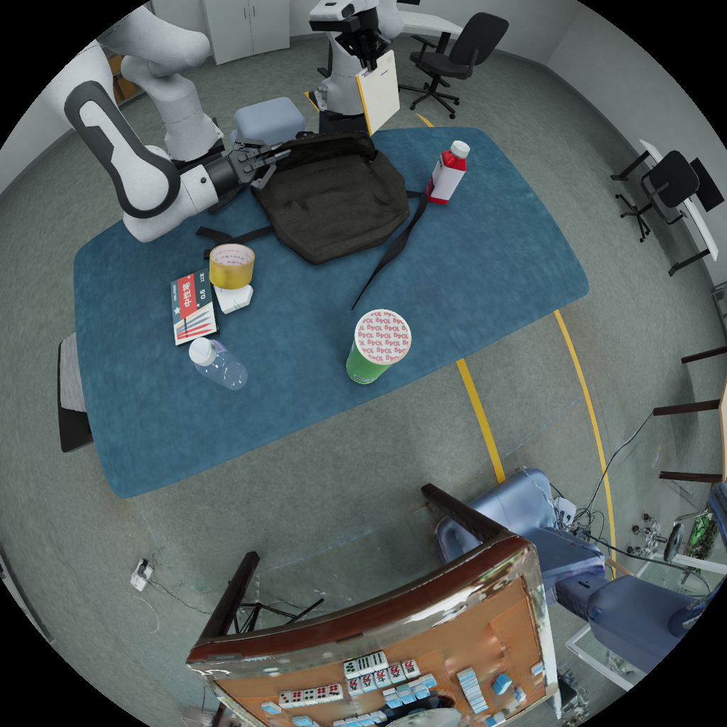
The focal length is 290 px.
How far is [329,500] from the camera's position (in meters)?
1.214

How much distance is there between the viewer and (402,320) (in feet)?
1.185

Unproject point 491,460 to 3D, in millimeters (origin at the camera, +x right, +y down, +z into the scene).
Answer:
(658, 497, 1336)

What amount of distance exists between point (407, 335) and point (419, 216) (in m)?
0.415

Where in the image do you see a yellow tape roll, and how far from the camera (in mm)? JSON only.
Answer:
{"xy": [237, 275], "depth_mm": 488}

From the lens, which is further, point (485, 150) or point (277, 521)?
point (277, 521)

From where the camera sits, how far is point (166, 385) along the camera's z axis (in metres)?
0.496

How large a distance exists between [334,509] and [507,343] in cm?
123.8

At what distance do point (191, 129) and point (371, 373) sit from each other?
0.796 meters

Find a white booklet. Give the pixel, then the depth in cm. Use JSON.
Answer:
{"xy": [378, 89], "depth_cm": 46.8}

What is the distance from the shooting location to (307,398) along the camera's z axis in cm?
52.9

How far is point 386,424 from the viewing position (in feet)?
4.294

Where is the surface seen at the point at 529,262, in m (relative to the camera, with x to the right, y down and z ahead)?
(0.443, -0.271, 0.658)

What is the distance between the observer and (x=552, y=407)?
1435mm

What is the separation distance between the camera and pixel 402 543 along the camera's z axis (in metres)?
1.210

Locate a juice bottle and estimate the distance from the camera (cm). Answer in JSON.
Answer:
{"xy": [447, 174], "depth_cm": 54.2}

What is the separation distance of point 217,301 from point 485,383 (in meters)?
1.294

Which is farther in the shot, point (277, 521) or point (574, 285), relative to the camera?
point (277, 521)

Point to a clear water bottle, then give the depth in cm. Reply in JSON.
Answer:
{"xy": [226, 370], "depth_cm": 40.0}

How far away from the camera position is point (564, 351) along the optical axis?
4.967 ft

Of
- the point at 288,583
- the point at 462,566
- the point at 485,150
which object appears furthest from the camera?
the point at 288,583

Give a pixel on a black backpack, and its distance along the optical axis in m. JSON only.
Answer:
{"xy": [326, 209], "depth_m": 0.572}
